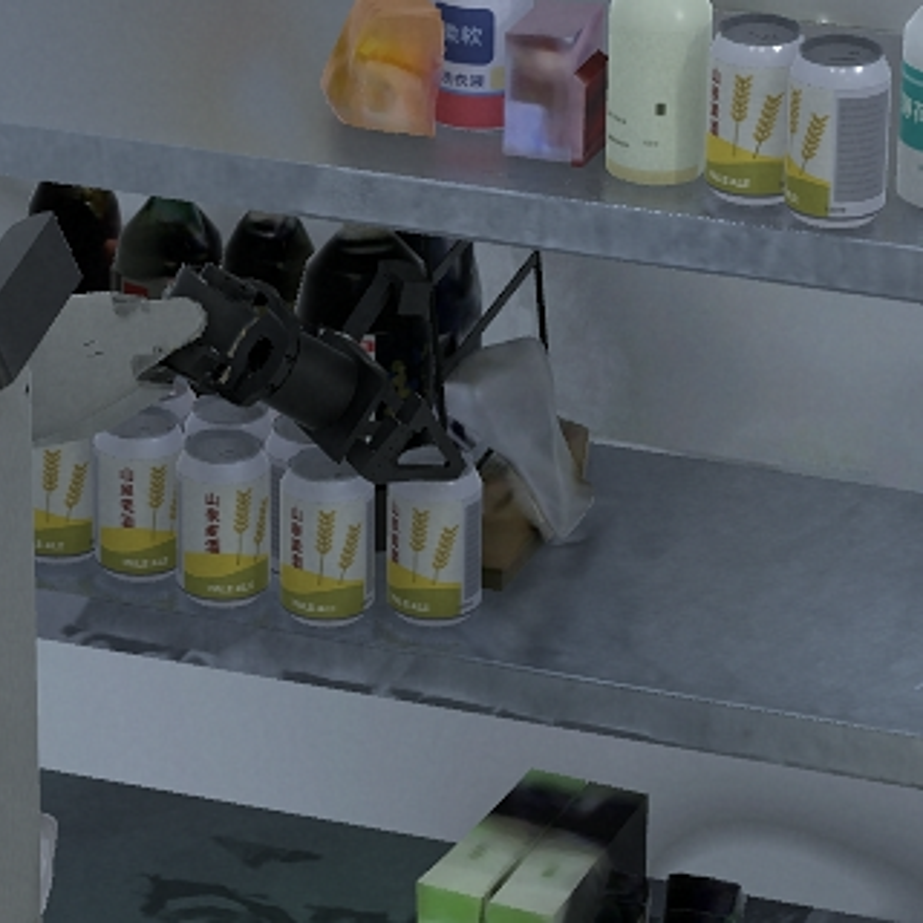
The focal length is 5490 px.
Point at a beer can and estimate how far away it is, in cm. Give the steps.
Location: (448, 535)
Edges: (386, 537), (481, 537)
Span in the image = 481 - 386 = 95 px
True span ≈ 6.7 cm
Depth = focal length * true span / span in the image = 5490 * 6.7 / 95 = 387.2 cm
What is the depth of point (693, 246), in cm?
363.4
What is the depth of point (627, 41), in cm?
363.8
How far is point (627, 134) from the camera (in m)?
3.66
